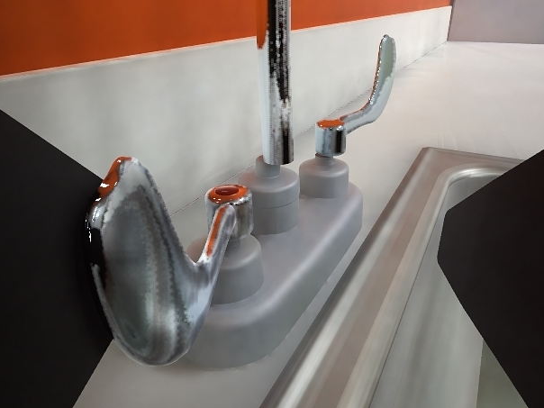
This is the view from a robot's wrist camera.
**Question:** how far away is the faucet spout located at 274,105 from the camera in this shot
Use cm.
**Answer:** I'd say 18.8 cm.

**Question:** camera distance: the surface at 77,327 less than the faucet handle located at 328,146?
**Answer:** Yep.

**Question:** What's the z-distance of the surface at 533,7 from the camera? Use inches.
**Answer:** Maybe 50.7 in.

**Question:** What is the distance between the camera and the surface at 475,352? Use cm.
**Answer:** About 31.4 cm from the camera.

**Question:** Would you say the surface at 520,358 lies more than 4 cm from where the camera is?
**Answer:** Yep.

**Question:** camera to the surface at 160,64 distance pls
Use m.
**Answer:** Approximately 0.251 m.

